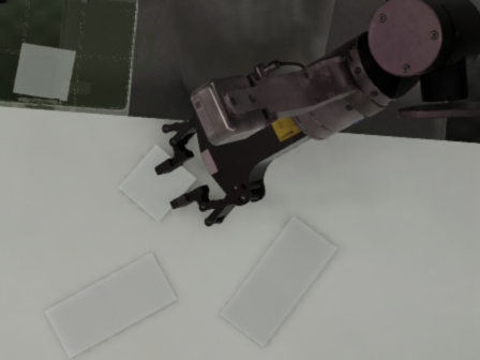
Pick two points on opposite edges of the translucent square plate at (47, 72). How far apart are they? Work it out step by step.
Physical size: about 5.2 cm
Edges: (17, 67), (71, 76)
Size in the image = sqrt((71 - 17)^2 + (76 - 67)^2) = 55 px
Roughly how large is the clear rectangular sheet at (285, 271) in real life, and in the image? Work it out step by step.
Physical size: about 10.7 cm
Edges: (240, 332), (316, 231)
Size in the image = sqrt((316 - 240)^2 + (332 - 231)^2) = 126 px
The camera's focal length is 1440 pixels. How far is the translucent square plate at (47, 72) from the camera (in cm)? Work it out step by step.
Distance from the camera = focal length * physical size / size in the image = 1440 * 5.2 / 55 = 136.1 cm
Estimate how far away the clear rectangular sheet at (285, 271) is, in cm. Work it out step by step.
Distance from the camera = focal length * physical size / size in the image = 1440 * 10.7 / 126 = 122.3 cm
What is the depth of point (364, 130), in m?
1.73
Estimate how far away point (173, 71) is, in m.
1.76
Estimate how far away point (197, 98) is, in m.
1.01
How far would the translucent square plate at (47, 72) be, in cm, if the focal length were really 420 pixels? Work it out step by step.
Distance from the camera = focal length * physical size / size in the image = 420 * 5.2 / 55 = 39.7 cm
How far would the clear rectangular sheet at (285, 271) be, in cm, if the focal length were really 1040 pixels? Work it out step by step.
Distance from the camera = focal length * physical size / size in the image = 1040 * 10.7 / 126 = 88.3 cm
